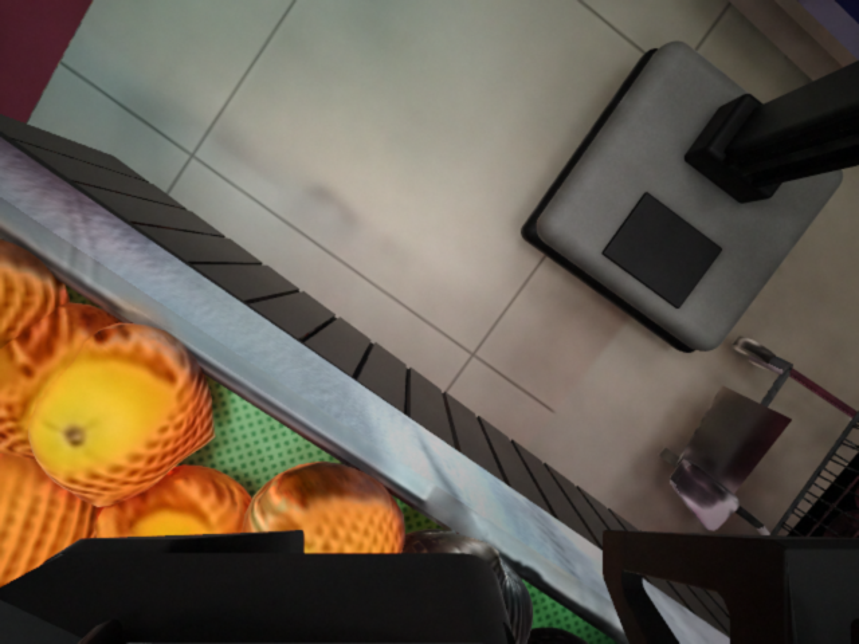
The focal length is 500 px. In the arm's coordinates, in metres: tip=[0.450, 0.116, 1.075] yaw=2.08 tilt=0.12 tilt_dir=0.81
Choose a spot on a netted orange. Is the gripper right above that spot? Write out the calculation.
Netted orange: at (126, 389)
Where the gripper would land: (416, 301)
Error right in the image ~ -0.159 m
Error up in the image ~ 0.022 m (as if seen from straight overhead; perspective puts the point's pixel below the landing spot)
Image right, in the arm's axes = (cos(yaw), sin(yaw)) = (cos(2.08), sin(2.08)) = (-0.487, 0.873)
Image up, in the arm's axes = (-sin(yaw), cos(yaw)) = (-0.873, -0.487)
Move = error right * image right + error up * image up = -0.159 * (-0.487, 0.873) + 0.022 * (-0.873, -0.487) = (0.058, -0.150) m
Goal = tip + move = (0.450, 0.116) + (0.058, -0.150) = (0.508, -0.034) m
Length of the move = sqrt(0.058**2 + (-0.150)**2) = 0.161 m
Lined up (within 0.02 m)? 0.161 >= 0.02, so no
